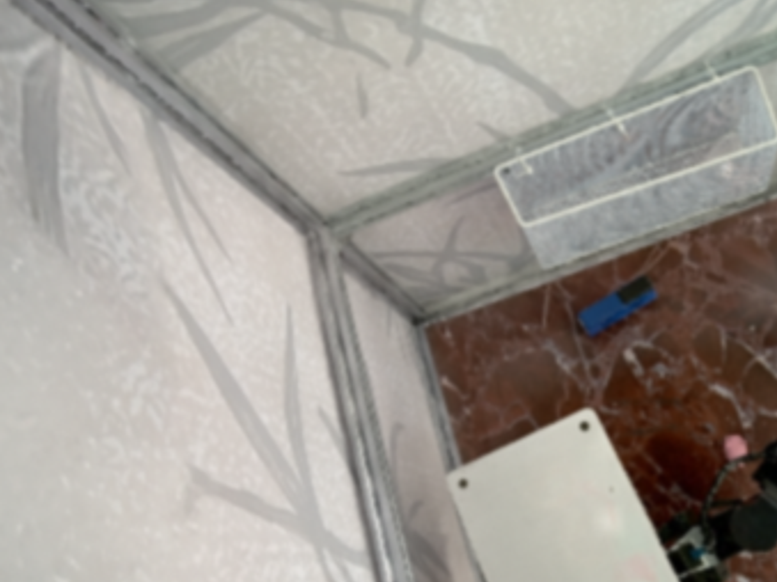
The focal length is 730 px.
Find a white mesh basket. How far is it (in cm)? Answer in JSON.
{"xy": [679, 136], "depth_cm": 102.9}
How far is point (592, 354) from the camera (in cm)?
124.0
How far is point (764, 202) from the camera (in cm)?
123.0
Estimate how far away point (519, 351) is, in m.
1.277
